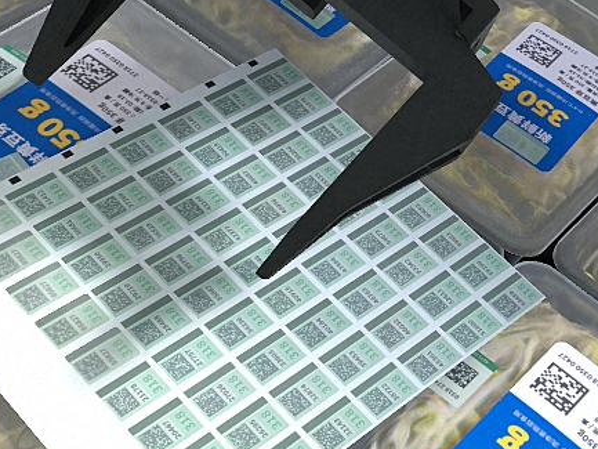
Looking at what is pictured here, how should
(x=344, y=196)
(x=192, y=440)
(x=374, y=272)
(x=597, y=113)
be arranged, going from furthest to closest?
(x=597, y=113)
(x=374, y=272)
(x=192, y=440)
(x=344, y=196)

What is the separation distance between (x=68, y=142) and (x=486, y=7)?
26.0cm

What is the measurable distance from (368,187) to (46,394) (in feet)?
0.586

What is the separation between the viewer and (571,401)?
1.780ft

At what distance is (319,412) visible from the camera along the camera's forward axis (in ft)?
1.668

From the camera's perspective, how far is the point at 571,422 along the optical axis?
1.757 feet

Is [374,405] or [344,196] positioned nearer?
[344,196]

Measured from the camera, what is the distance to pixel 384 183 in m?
0.369

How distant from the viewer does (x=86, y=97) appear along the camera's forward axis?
593mm

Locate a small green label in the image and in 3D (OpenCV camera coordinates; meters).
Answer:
[113, 350], at (-0.071, 0.049, 0.505)

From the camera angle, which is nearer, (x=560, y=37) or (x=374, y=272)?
(x=374, y=272)

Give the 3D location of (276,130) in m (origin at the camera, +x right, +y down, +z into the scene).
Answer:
(-0.010, -0.043, 0.599)

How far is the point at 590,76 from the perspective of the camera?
675mm

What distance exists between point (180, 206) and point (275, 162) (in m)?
0.053

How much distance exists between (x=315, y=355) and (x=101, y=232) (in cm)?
10.2

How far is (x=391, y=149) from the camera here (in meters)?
0.367

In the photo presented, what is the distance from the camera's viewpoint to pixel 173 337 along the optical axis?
1.691 feet

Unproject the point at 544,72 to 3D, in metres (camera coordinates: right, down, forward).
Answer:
(0.126, -0.078, 0.668)
